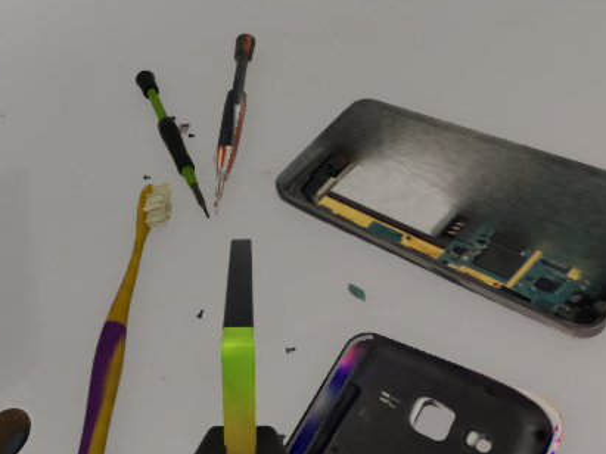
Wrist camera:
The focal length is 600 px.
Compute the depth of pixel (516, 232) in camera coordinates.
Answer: Approximately 24.6 cm.
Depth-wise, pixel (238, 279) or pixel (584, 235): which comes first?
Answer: Going with pixel (238, 279).
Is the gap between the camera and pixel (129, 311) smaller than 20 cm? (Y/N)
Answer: N
